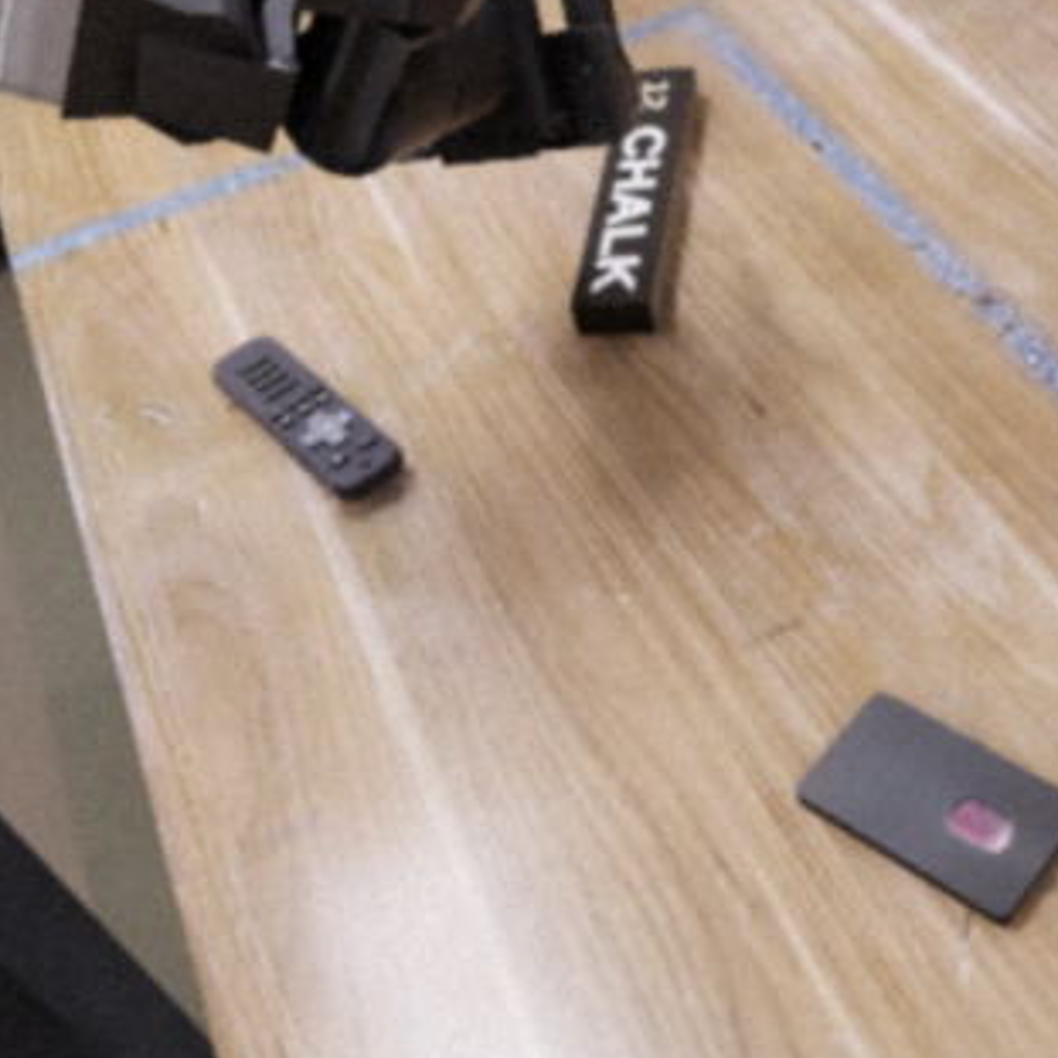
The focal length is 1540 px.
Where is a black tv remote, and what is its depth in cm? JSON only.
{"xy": [335, 430], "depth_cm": 77.9}
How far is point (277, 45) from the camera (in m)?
0.570
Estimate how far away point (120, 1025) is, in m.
1.040
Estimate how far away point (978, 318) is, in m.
0.797
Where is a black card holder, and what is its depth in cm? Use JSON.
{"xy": [1008, 841], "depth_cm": 59.3}
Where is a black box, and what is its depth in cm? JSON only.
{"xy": [644, 195], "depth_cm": 86.7}
